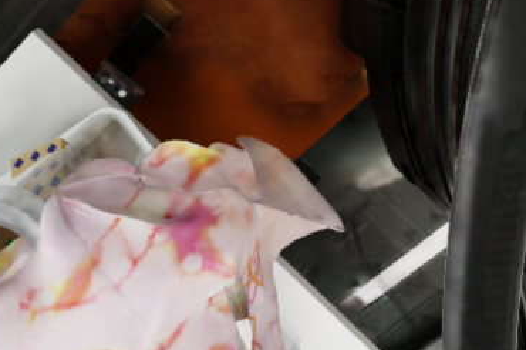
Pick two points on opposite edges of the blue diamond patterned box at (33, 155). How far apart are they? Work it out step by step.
Actual span ~ 5.4 cm
Edges: (11, 169), (62, 139)
Apparent span = sqrt((62 - 11)**2 + (169 - 139)**2) = 59 px
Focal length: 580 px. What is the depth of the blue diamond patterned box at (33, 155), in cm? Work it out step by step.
Depth = focal length * actual span / apparent span = 580 * 5.4 / 59 = 53.1 cm
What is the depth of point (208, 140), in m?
1.38
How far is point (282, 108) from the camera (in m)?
1.34
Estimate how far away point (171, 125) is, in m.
1.38
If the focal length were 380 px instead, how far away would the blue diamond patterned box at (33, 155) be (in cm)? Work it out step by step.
Depth = focal length * actual span / apparent span = 380 * 5.4 / 59 = 34.8 cm
